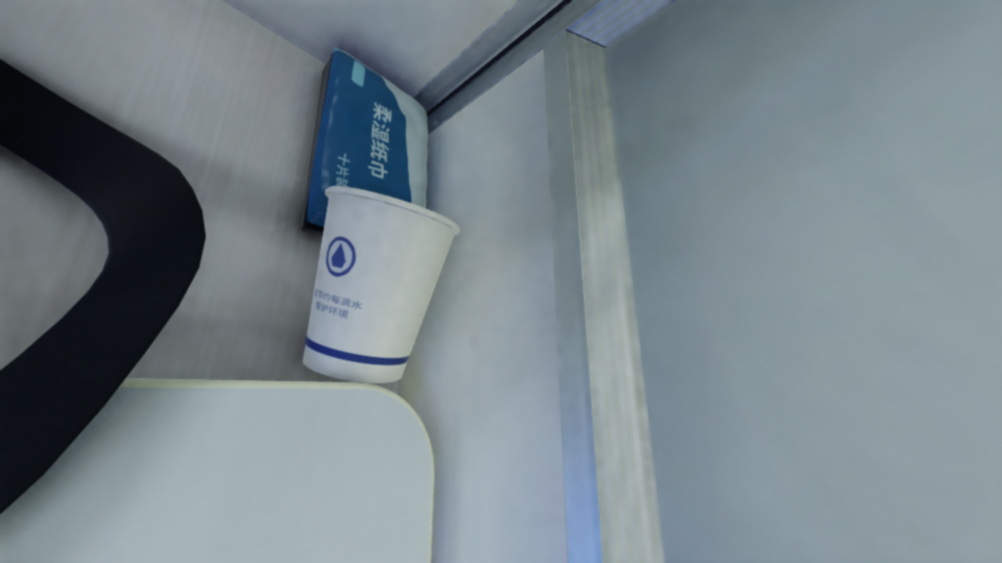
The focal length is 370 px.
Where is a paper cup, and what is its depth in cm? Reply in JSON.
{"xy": [356, 286], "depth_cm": 17.2}
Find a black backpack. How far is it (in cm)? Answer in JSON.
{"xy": [75, 374], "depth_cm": 9.3}
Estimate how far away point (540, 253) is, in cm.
19.5
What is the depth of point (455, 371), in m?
0.219
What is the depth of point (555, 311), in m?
0.180
